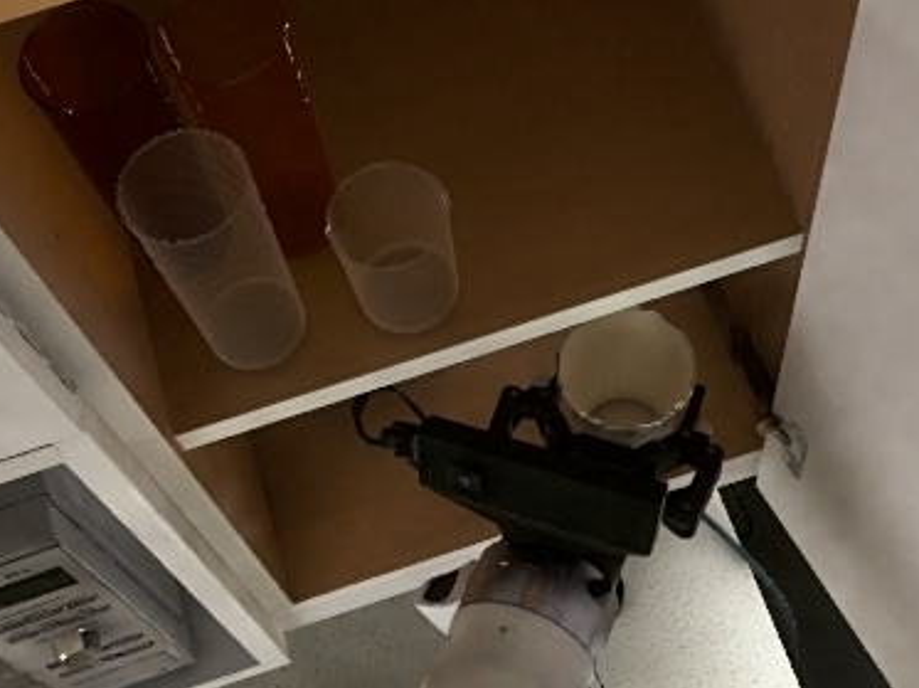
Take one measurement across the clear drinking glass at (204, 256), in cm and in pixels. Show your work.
Physical span ≈ 5.5 cm
Edges: (165, 276), (270, 223)
Apparent span = √((270 - 165)² + (276 - 223)²) = 118 px
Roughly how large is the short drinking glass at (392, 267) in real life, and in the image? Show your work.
Physical span ≈ 8.9 cm
Edges: (381, 162), (400, 332)
Apparent span = √((400 - 381)² + (332 - 162)²) = 171 px
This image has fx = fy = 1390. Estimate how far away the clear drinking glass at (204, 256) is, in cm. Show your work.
Depth = focal length · physical span / apparent span = 1390 · 5.5 / 118 = 64.8 cm
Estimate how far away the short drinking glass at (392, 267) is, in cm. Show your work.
Depth = focal length · physical span / apparent span = 1390 · 8.9 / 171 = 72.3 cm
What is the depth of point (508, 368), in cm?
103.2
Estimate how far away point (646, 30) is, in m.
0.803
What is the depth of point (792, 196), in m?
0.744
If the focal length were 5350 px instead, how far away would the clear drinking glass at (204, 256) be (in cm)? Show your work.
Depth = focal length · physical span / apparent span = 5350 · 5.5 / 118 = 249.4 cm
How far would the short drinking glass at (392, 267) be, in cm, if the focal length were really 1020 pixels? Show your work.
Depth = focal length · physical span / apparent span = 1020 · 8.9 / 171 = 53.1 cm
